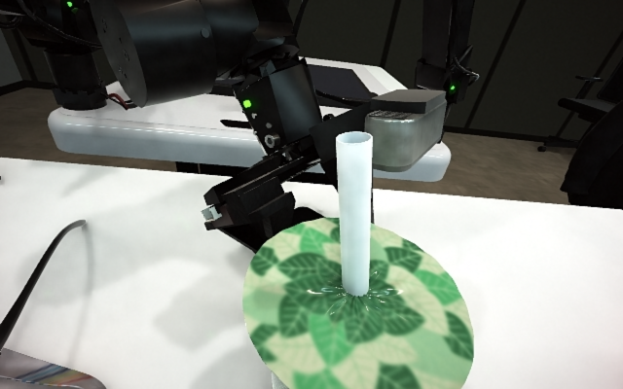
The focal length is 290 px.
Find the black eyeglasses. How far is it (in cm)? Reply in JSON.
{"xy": [11, 315], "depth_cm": 14.3}
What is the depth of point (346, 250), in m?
0.108
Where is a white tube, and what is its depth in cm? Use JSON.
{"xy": [355, 177], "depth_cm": 9.0}
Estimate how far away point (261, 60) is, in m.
0.195
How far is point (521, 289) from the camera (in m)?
0.257
